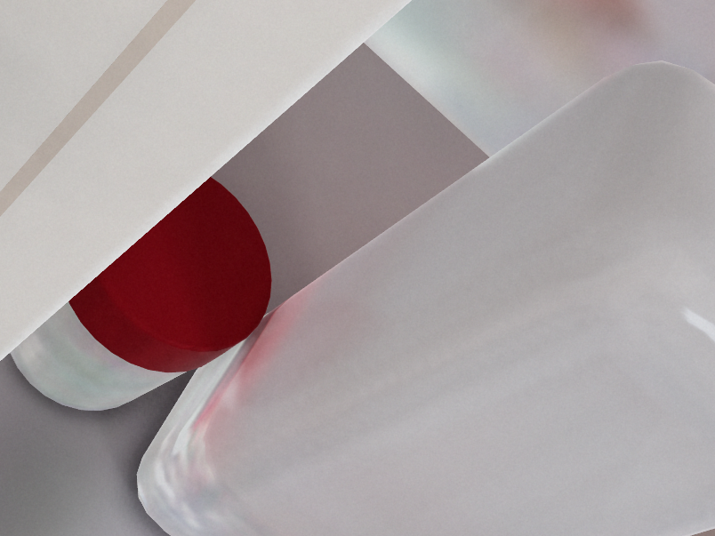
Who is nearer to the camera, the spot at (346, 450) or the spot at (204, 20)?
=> the spot at (204, 20)
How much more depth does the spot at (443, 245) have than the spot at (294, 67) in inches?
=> 4.0 inches
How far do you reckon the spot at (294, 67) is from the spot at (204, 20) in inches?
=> 0.3 inches
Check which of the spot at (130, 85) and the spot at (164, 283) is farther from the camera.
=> the spot at (164, 283)
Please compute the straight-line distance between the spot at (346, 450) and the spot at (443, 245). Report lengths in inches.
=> 1.6 inches
